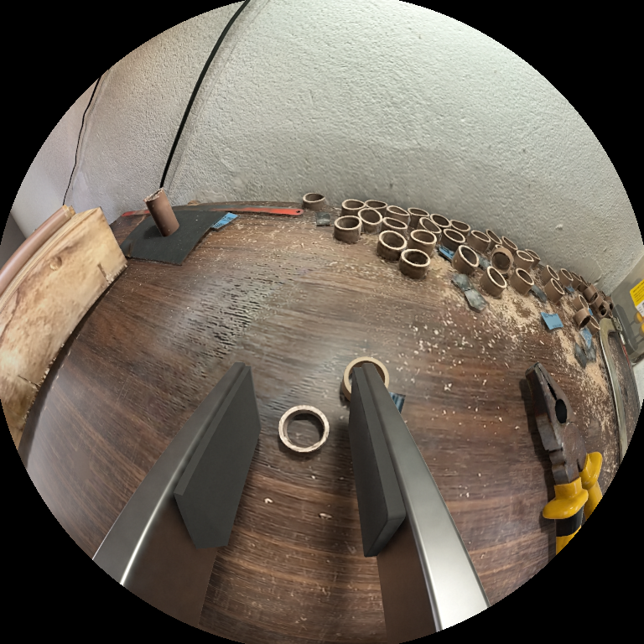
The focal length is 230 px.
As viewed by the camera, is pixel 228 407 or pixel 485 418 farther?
pixel 485 418

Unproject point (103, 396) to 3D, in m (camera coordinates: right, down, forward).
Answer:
(-0.144, 0.049, 0.095)

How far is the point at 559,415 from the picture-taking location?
0.07 m

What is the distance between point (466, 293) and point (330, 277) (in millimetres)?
95

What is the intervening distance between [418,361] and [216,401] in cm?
9.8

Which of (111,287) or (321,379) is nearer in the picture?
(321,379)

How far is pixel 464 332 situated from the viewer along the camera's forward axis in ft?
0.40

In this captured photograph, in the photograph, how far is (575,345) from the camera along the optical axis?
0.353 ft

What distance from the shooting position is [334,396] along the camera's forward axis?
4.06 inches

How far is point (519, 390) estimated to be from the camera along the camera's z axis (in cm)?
9.8

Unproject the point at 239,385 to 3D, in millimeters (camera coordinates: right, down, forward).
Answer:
(-24, 18, 62)

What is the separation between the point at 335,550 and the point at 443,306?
147 millimetres

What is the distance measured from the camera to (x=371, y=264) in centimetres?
15.1

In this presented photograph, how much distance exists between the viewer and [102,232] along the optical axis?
0.395 ft

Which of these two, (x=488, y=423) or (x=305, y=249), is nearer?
(x=488, y=423)

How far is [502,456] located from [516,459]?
1.3 cm

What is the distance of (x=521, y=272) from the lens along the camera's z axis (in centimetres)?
13.9
